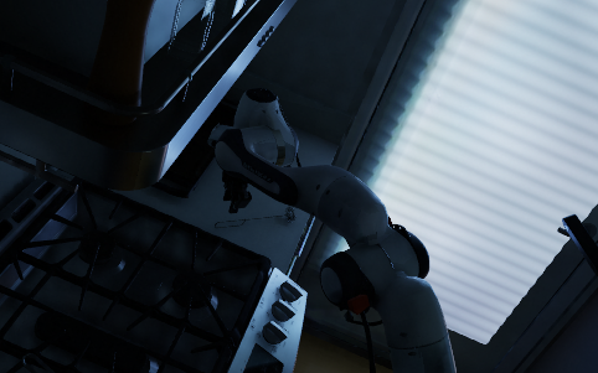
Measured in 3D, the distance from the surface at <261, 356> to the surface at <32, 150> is 3ft.
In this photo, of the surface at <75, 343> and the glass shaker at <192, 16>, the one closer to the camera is the glass shaker at <192, 16>.
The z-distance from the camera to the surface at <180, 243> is 6ft.
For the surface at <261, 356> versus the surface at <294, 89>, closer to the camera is the surface at <261, 356>.
